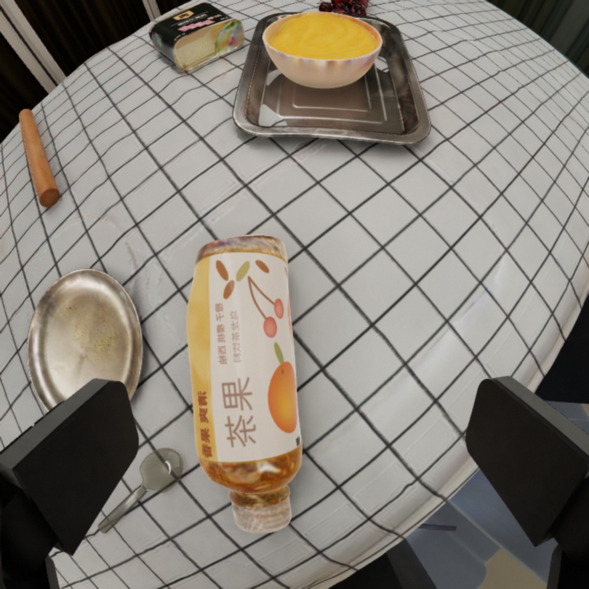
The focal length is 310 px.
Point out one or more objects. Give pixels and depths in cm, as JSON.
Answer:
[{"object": "fruit drink bottle", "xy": [251, 414], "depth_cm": 14.7}, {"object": "brown wooden rolling pin", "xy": [36, 153], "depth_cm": 24.3}]

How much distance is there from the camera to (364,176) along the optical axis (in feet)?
0.796

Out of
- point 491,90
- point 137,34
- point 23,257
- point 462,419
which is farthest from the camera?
point 137,34

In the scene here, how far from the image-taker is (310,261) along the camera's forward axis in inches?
8.92

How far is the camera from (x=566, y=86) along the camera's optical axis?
0.292 m

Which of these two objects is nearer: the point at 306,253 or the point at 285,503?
the point at 285,503

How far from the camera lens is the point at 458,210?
23.4 centimetres

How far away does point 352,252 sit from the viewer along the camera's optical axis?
0.745 feet

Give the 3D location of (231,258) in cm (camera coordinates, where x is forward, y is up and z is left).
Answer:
(16.1, 2.0, 3.4)

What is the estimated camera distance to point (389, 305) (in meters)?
0.217

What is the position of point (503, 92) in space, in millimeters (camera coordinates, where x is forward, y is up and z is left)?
(276, 270, -279)

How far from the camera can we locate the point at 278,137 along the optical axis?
253 millimetres

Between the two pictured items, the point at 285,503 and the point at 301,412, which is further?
the point at 301,412

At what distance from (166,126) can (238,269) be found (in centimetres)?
21.6

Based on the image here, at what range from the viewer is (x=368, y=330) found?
8.42 inches

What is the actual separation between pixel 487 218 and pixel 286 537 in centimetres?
31.2

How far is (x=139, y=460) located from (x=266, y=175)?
0.257 m

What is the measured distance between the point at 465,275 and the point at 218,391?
0.203 metres
